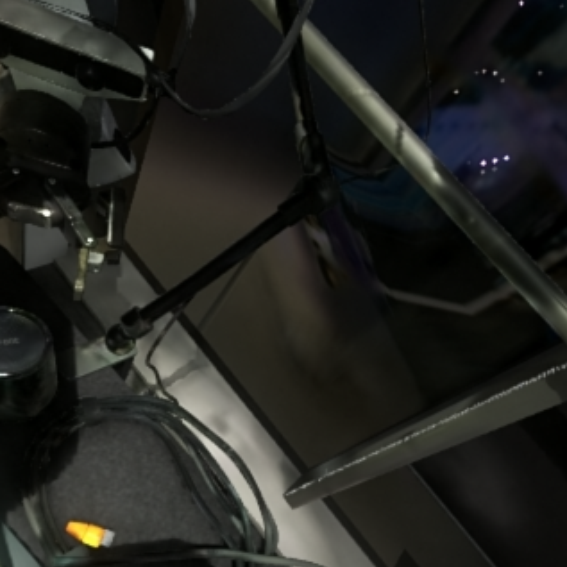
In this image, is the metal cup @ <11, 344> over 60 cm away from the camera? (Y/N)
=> N
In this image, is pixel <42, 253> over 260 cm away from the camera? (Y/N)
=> N
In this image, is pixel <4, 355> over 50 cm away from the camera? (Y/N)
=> N
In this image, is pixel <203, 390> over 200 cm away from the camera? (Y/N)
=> N
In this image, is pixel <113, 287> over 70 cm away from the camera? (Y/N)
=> Y
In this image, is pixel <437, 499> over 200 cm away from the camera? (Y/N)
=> N
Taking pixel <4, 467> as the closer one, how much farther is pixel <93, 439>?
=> ~4.1 cm
